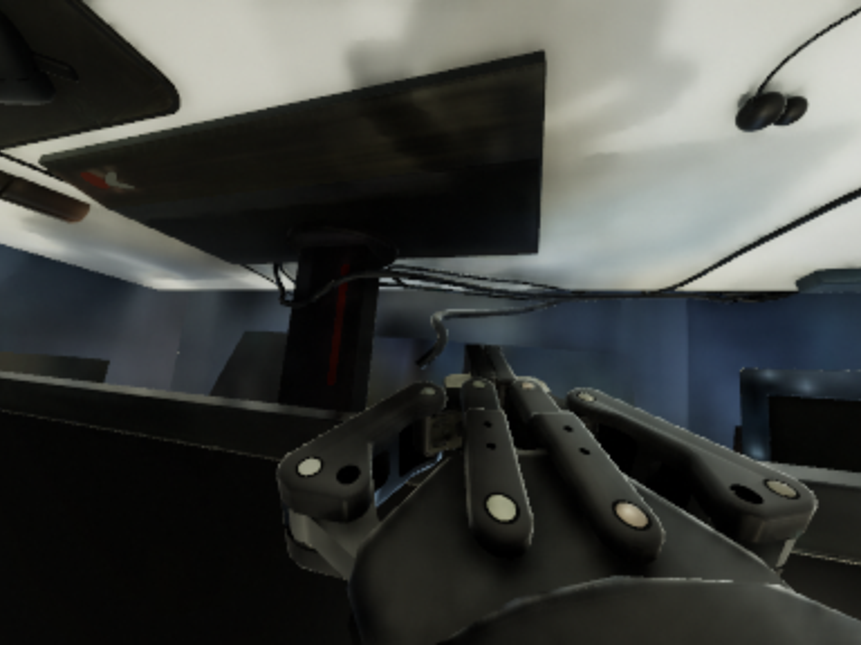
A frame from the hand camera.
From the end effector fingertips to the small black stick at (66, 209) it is 34.2 cm.
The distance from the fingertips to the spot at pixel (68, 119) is 24.9 cm.
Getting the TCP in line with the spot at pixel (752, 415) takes 25.1 cm right and 9.7 cm down.
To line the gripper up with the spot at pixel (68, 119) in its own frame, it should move 21.5 cm left and 11.5 cm up.
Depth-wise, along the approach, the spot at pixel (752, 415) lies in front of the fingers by 10.9 cm.
